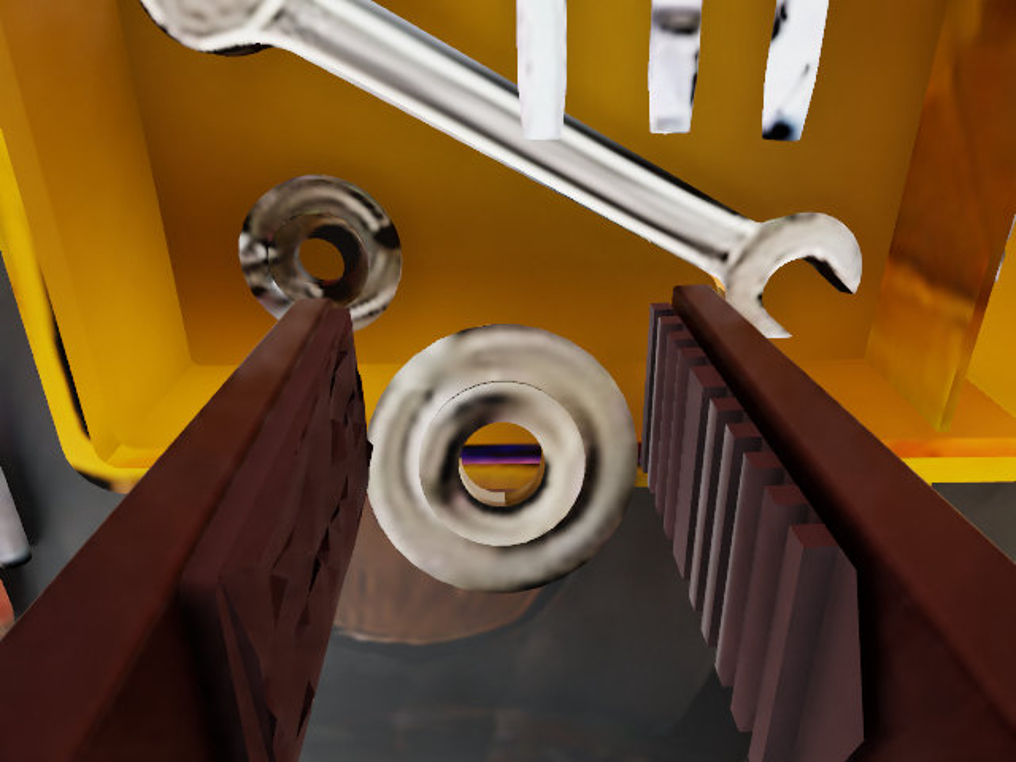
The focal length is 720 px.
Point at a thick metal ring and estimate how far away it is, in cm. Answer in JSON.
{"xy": [565, 505], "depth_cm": 8.2}
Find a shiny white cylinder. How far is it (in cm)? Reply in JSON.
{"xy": [783, 105], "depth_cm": 12.5}
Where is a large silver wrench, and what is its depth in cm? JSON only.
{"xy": [491, 127], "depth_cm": 12.8}
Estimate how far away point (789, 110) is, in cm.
12.5
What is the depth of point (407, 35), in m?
0.121
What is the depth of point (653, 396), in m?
0.076
